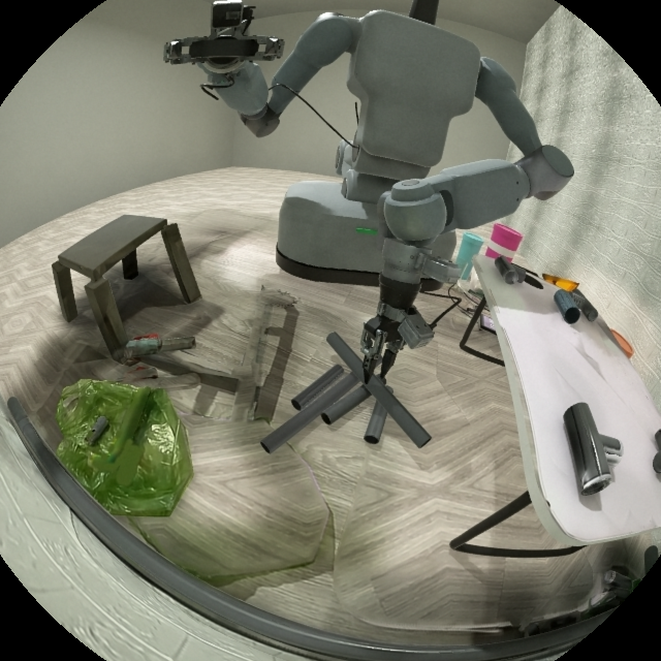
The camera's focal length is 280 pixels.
Between the spot at [313, 634] and the spot at [163, 415], the one lying at greater depth is the spot at [163, 415].
The short gray pipe at pixel [314, 386] lies at roughly 20 inches from the camera.
The distance between the lens and the green plastic bag at pixel [116, 445] is 14 inches.
Seen from the camera, the gray pipe fitting at pixel [583, 430] lies at a depth of 6 inches.
The distance from the camera to the long gray pipe at pixel [391, 405] is 18 inches.
Between the low gray stool at pixel [98, 247] and the spot at [91, 441], the one closer to the camera is the spot at [91, 441].
From the viewpoint of this photo, the spot at [462, 196] is 14 inches away.
